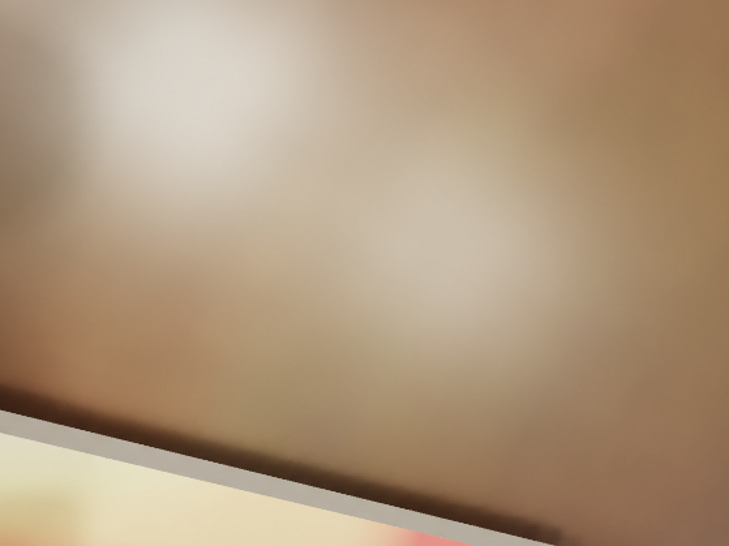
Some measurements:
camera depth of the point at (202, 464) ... 16.8 centimeters
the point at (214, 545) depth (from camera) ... 16.3 centimeters
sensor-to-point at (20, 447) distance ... 14.8 centimeters
